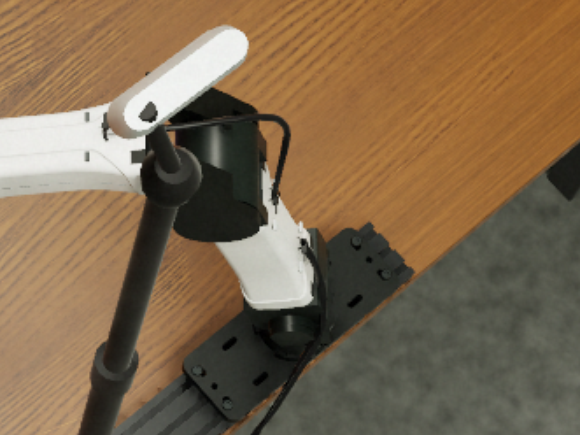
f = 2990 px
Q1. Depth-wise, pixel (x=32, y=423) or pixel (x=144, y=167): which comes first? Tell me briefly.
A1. Weighing pixel (x=32, y=423) against pixel (x=144, y=167) for camera distance, the nearer is pixel (x=144, y=167).

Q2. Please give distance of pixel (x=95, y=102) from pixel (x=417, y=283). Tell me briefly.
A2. distance from pixel (x=95, y=102) to pixel (x=417, y=283) is roughly 0.87 meters

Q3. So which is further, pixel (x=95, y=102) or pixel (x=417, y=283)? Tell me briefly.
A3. Of the pair pixel (x=95, y=102) and pixel (x=417, y=283), the one farther out is pixel (x=417, y=283).

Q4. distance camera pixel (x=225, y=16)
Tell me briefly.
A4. The z-distance from the camera to pixel (x=225, y=16) is 2.69 meters.

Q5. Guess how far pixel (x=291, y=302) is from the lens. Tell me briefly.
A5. The camera is separated from pixel (x=291, y=302) by 2.40 meters.

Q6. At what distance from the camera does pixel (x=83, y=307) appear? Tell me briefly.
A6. Measured from the camera, pixel (x=83, y=307) is 2.57 meters away.

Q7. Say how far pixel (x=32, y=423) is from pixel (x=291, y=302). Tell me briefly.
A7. The distance separating pixel (x=32, y=423) and pixel (x=291, y=302) is roughly 0.28 meters.

